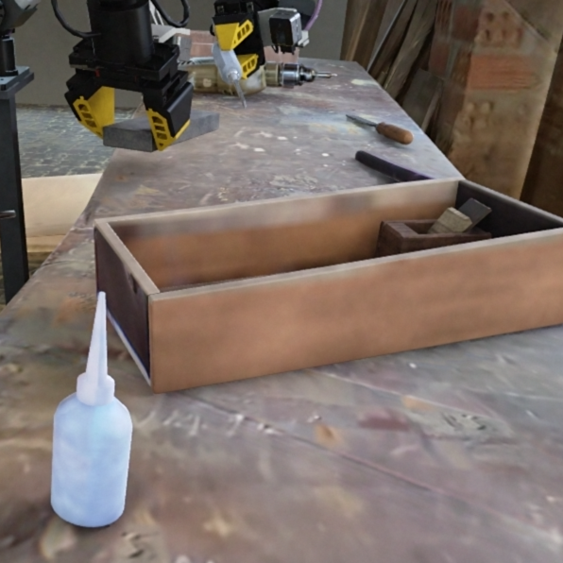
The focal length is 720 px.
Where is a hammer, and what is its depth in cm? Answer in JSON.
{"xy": [415, 175], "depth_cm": 84.1}
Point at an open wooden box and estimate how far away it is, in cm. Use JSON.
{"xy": [210, 274], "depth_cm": 57.1}
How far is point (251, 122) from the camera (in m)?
1.152
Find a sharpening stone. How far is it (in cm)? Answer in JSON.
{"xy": [125, 130], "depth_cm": 73.5}
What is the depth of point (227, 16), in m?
1.055
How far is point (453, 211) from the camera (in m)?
0.607
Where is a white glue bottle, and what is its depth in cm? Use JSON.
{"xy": [78, 428], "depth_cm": 30.9}
